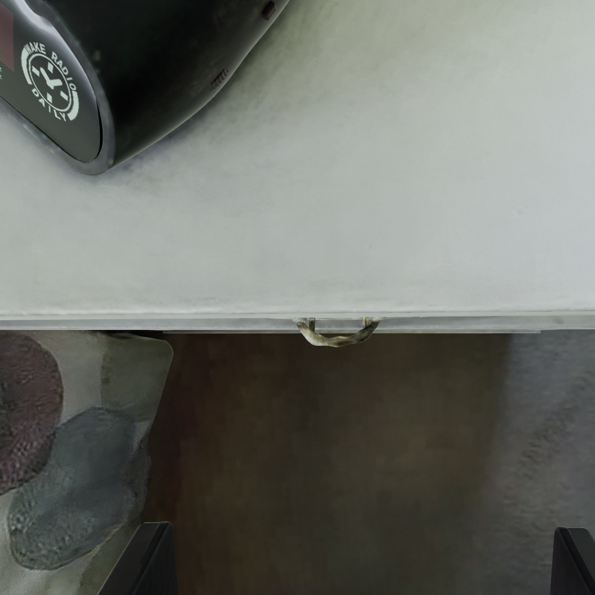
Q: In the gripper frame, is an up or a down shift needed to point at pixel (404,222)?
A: Up.
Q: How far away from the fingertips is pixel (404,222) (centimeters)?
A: About 8.3 cm.
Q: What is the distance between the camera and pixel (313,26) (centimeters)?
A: About 18.1 cm.
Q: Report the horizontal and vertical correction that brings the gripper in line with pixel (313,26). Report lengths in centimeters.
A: Left by 1.4 cm, then up by 12.8 cm.
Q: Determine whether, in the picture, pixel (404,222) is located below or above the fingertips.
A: Above.
